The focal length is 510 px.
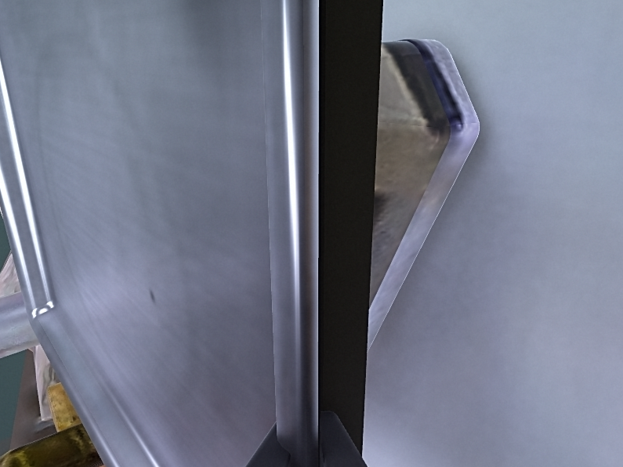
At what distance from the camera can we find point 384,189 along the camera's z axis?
0.538 ft

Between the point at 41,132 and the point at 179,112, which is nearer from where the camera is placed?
the point at 179,112

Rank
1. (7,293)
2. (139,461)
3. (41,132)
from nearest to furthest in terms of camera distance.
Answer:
(139,461), (41,132), (7,293)

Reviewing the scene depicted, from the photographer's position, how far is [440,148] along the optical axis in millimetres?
159

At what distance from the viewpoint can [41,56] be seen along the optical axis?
0.229 metres

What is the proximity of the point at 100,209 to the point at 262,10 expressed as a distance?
16.8 centimetres

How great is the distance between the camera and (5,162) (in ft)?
1.090

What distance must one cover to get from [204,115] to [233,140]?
1.3 centimetres

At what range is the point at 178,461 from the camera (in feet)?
0.676

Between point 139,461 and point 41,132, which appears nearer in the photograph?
point 139,461

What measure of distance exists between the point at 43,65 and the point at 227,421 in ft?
0.592

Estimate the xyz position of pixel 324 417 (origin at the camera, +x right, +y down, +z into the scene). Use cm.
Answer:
(0.3, 3.7, 10.1)

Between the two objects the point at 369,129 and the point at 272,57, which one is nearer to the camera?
the point at 272,57

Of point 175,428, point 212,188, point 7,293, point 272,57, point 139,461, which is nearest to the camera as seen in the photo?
point 272,57

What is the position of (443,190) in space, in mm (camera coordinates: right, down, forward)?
(46, -15, 176)

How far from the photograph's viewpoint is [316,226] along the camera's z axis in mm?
69

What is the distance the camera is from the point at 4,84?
1.036 ft

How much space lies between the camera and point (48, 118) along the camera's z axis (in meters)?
0.247

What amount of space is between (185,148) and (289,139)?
0.243ft

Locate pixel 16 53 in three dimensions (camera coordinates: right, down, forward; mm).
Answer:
(-156, -95, 273)

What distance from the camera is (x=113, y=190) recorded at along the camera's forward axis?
190 mm

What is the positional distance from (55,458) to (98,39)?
0.460 m

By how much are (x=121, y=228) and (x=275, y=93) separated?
0.146 metres
